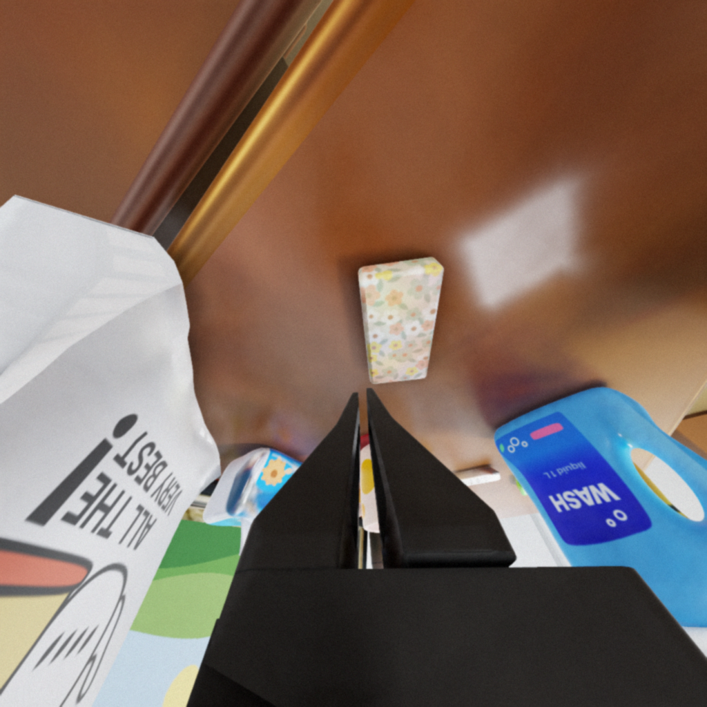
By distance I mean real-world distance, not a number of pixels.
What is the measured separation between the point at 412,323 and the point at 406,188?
0.082 m

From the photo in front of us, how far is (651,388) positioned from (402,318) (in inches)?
14.16

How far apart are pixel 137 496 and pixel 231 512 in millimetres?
133

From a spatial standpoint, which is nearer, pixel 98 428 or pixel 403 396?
pixel 98 428

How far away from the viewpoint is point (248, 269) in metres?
0.144

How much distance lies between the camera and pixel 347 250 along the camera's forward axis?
0.139 m

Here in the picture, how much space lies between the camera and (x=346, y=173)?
113 millimetres

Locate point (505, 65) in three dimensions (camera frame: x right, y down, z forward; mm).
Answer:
(66, -126, 91)

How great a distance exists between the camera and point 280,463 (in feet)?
1.044

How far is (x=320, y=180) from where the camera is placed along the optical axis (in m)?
0.114

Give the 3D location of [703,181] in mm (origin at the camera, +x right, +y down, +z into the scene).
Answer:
(204, -101, 122)

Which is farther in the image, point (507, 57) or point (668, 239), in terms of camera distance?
point (668, 239)

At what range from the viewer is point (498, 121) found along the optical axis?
0.102 meters

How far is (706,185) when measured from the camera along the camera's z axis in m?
0.123

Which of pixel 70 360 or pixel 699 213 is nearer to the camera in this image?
pixel 70 360

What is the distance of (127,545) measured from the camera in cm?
17.5

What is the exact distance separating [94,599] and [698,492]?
49.5cm
